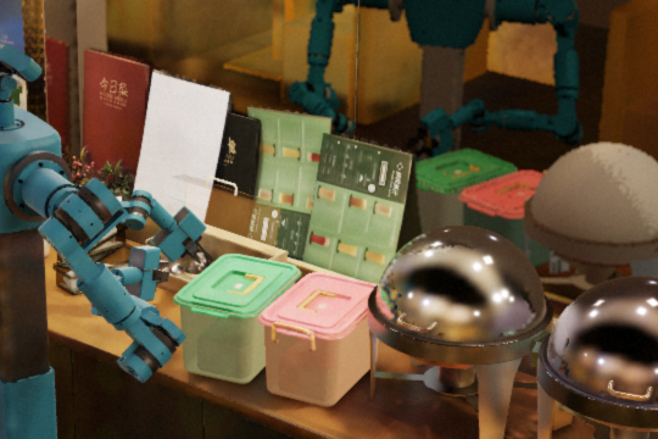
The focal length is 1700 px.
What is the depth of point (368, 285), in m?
4.47
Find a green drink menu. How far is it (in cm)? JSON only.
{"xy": [369, 199], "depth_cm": 477.5}
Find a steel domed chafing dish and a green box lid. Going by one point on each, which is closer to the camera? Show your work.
Steel domed chafing dish: pixel (489, 310), depth ~ 404.5 cm
Green box lid: pixel (239, 274), depth ~ 454.2 cm
Depths: 404.5 < 454.2
Closer: steel domed chafing dish
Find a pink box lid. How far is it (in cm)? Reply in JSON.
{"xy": [321, 307], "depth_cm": 436.3}
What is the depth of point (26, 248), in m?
4.22
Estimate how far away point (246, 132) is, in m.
5.00
